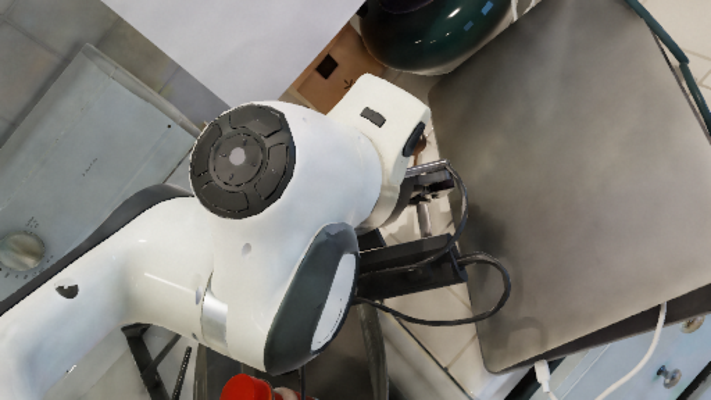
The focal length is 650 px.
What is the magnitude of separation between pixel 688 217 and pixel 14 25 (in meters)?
0.79

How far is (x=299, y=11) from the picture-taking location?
0.62 m

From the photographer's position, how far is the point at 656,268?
1.639 feet

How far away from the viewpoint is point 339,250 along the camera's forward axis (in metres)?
0.41

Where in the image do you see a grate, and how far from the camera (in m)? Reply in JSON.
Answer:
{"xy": [139, 350], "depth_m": 0.915}

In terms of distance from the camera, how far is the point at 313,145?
0.38 m

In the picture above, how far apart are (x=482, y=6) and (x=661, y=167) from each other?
28.9 cm

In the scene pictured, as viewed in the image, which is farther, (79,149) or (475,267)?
(79,149)

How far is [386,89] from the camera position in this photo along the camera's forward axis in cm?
50.7

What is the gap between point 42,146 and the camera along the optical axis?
80.9 centimetres

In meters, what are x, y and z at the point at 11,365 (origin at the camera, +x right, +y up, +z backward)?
(-0.173, -0.083, -0.325)

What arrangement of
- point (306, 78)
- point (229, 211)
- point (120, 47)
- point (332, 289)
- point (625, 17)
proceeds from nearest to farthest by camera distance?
point (229, 211) → point (332, 289) → point (625, 17) → point (306, 78) → point (120, 47)

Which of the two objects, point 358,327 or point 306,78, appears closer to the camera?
point 358,327

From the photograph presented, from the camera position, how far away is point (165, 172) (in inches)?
34.29

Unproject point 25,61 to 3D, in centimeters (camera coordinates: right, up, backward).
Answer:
(-42.8, 17.9, -84.1)

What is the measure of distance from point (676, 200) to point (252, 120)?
33.9 centimetres

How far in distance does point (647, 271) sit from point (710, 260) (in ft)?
0.15

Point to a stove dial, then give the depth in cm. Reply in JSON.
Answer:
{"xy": [29, 246], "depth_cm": 83.5}

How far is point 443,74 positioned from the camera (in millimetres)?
810
